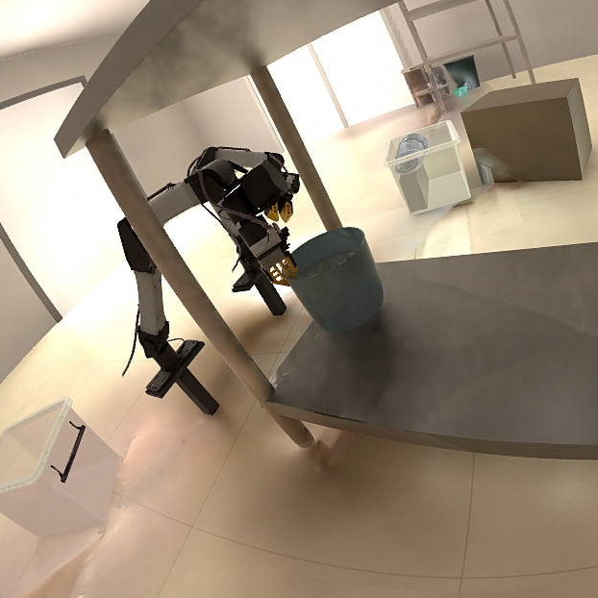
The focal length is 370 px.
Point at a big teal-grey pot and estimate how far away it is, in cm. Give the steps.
Position in the image: (360, 279)
Endpoints: (299, 300), (374, 262)
Size in the image = √((374 - 299)² + (300 - 262)²) = 84 px
Physical size ≈ 16.3 cm
Distance = focal length · physical size / size in the image = 370 · 16.3 / 84 = 71.8 cm
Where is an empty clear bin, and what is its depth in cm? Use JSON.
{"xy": [58, 447], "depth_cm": 72.9}
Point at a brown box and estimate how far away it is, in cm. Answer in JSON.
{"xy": [518, 139], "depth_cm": 131.5}
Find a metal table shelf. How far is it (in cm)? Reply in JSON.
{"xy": [530, 344], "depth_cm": 53.1}
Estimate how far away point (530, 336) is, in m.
0.545
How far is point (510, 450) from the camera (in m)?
0.420
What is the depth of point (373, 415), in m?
0.557
